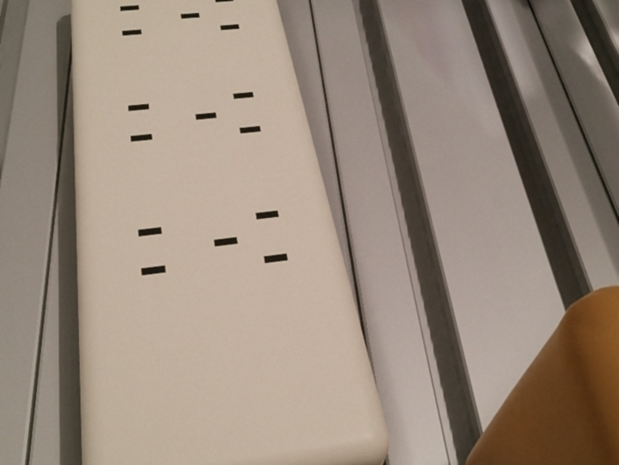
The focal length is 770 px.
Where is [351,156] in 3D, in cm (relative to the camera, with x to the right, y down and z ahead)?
(1.4, -2.5, 25.5)

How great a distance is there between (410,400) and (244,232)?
0.208ft

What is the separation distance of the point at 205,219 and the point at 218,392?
0.049 meters

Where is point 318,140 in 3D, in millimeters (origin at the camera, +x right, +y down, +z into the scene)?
(3, -31, 259)

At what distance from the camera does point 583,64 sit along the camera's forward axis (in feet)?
0.949

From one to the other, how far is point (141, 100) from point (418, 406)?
118 mm

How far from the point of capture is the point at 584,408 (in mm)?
120

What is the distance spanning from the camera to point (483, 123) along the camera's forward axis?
26.8 cm

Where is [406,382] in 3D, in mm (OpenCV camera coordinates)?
(27, 41, 210)

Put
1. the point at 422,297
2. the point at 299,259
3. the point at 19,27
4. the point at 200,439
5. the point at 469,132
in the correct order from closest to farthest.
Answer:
the point at 200,439 < the point at 299,259 < the point at 422,297 < the point at 469,132 < the point at 19,27

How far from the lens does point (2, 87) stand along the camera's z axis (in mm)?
281

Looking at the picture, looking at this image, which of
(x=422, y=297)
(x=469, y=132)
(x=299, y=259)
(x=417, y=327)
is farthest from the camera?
(x=469, y=132)

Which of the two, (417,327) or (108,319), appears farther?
(417,327)

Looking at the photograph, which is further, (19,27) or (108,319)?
(19,27)

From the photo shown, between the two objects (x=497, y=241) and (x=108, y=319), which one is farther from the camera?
(x=497, y=241)

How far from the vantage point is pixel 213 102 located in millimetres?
227

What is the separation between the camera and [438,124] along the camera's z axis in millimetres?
266

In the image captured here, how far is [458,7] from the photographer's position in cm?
30.4

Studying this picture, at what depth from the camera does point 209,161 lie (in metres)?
0.214

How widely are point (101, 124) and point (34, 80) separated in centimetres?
6.3

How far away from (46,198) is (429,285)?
123 mm

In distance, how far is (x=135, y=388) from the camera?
174 mm

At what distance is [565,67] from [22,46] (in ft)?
0.655
